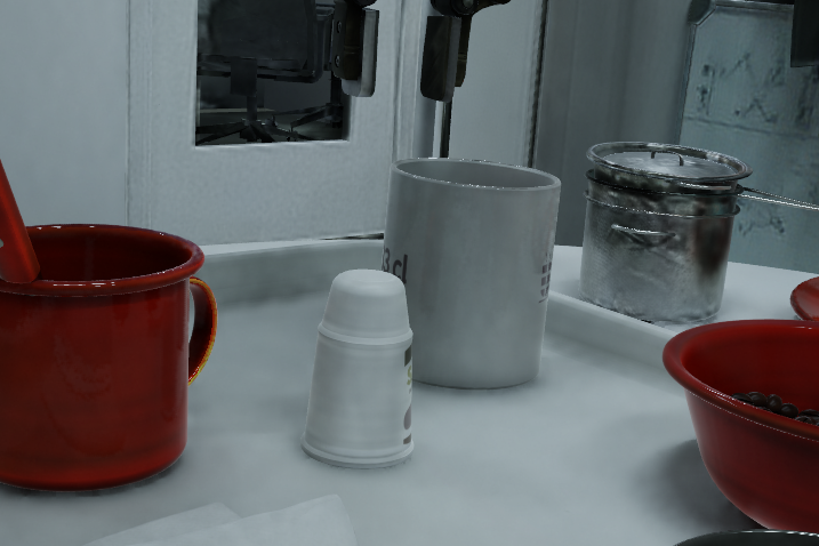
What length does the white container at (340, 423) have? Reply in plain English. Looks like 7.7 centimetres.
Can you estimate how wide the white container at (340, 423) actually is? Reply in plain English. Somewhere near 3.9 centimetres.
